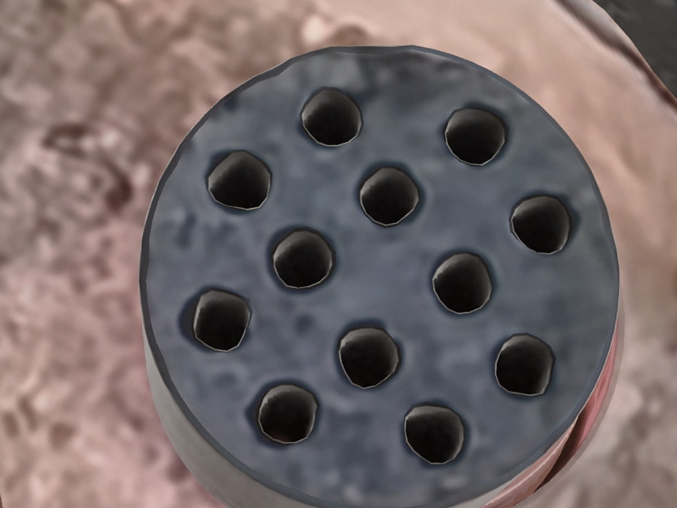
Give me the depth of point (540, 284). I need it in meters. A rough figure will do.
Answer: 0.54 metres
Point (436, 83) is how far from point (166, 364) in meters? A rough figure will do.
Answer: 0.08 metres
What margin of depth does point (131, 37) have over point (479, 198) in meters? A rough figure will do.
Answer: 0.10 metres
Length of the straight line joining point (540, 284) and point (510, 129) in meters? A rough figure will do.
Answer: 0.03 metres
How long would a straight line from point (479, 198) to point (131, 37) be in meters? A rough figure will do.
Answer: 0.13 metres
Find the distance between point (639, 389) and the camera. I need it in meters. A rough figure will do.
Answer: 0.63 metres
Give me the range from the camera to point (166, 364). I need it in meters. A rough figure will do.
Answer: 0.53 metres
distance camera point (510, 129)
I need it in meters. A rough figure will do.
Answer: 0.54 metres
